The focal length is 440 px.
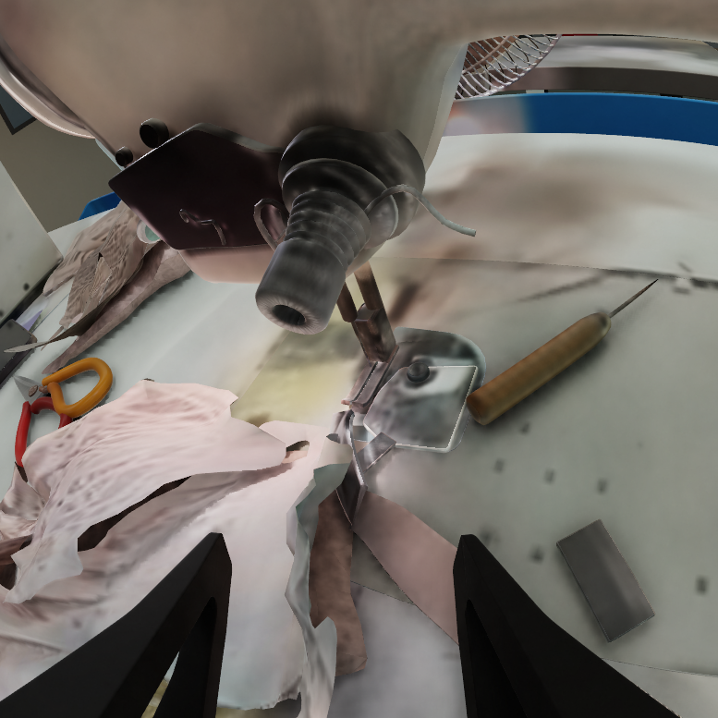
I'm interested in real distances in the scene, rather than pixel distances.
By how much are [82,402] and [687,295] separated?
1.157 ft

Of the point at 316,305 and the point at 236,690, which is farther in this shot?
the point at 236,690

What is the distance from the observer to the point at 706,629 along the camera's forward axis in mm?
84

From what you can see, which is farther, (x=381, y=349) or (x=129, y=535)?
(x=381, y=349)

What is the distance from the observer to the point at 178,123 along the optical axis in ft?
0.273

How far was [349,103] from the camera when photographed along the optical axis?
6.2 centimetres

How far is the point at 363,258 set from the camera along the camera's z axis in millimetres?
104

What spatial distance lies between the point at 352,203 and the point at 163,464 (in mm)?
129

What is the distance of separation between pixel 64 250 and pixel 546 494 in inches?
32.65

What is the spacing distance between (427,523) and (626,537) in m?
0.068

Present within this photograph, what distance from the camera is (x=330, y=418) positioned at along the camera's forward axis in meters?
0.191

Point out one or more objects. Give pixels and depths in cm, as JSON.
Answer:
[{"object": "wooden handled awl", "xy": [572, 338], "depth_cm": 16.3}, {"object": "standing fan", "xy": [538, 60], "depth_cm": 56.5}]

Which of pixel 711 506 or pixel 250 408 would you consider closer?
pixel 711 506

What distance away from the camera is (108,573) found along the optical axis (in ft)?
0.438

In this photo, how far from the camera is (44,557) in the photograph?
0.392 ft

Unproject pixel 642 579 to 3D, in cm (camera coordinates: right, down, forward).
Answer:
(8.7, 6.6, 10.4)

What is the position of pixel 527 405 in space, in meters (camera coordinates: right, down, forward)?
(0.066, 0.018, 0.164)

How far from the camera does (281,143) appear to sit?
7.8cm
